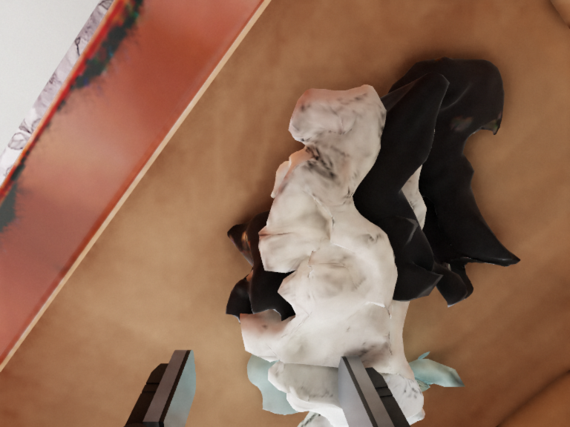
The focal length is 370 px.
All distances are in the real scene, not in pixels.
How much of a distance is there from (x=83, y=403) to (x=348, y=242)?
0.192 meters

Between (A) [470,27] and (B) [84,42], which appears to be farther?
(B) [84,42]

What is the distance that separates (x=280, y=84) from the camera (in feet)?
0.504

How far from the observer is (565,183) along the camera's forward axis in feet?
0.621

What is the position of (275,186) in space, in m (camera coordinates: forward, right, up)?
(0.141, -0.004, 0.010)

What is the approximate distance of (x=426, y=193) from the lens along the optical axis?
0.170 meters

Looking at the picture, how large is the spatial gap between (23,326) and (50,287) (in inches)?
0.49

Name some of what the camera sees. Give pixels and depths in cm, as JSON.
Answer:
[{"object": "white crumpled cloth", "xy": [346, 312], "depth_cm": 13.1}]

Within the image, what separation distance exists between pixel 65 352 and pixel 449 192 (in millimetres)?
209

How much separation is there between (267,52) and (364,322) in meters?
0.113

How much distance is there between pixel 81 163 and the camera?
6.8cm

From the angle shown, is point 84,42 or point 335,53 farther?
point 84,42

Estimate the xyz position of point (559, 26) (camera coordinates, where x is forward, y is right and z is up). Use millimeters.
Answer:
(158, 117, 80)

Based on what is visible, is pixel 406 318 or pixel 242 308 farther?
pixel 406 318

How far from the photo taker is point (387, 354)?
14.5 centimetres

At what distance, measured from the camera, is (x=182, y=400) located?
137mm

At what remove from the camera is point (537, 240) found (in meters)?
0.201

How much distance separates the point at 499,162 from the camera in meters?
0.180
